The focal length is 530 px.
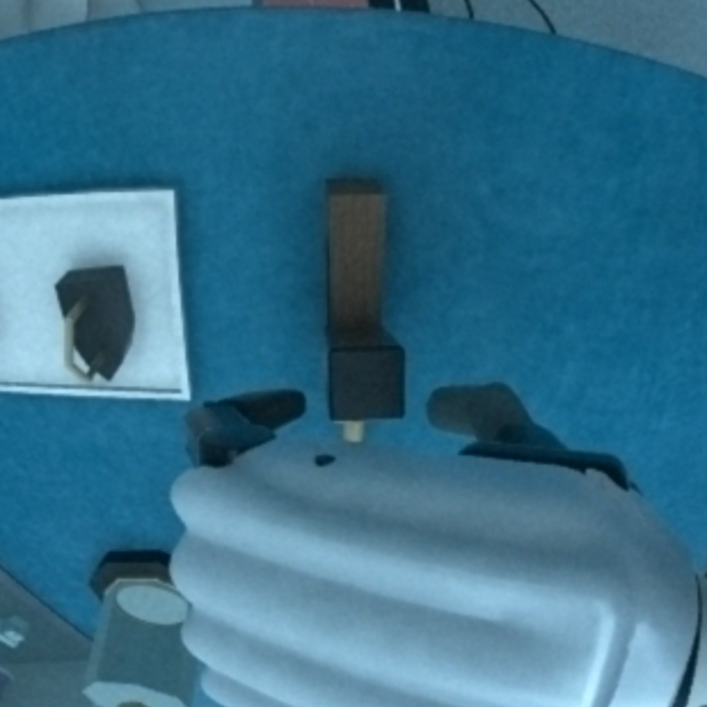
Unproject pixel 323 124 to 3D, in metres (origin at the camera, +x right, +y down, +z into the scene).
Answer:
(-0.012, -0.096, 0.207)

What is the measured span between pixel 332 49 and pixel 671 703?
0.755ft

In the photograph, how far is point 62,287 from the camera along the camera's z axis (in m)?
0.209

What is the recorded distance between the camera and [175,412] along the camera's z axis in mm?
278

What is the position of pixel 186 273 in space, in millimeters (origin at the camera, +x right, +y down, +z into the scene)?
(-78, -38, 236)

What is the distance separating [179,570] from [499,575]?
69 millimetres

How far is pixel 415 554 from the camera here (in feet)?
0.258

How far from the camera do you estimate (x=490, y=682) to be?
0.070 m

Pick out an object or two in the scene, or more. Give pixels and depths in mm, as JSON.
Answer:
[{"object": "cover", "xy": [149, 669], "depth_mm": 276}, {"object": "plinth", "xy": [156, 563], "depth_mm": 330}, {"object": "iron", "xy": [99, 339], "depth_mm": 225}]

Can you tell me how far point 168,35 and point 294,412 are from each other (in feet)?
0.527

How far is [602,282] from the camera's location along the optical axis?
258 millimetres

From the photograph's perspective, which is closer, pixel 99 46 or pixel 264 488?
pixel 264 488

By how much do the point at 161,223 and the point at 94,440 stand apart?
14.6 cm

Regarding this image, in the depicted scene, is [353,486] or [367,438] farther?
[367,438]

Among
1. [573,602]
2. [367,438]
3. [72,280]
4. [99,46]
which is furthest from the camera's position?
[367,438]

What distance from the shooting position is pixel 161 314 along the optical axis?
24.1 cm

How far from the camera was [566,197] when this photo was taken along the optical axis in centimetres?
23.2

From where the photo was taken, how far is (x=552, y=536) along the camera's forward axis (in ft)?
0.245
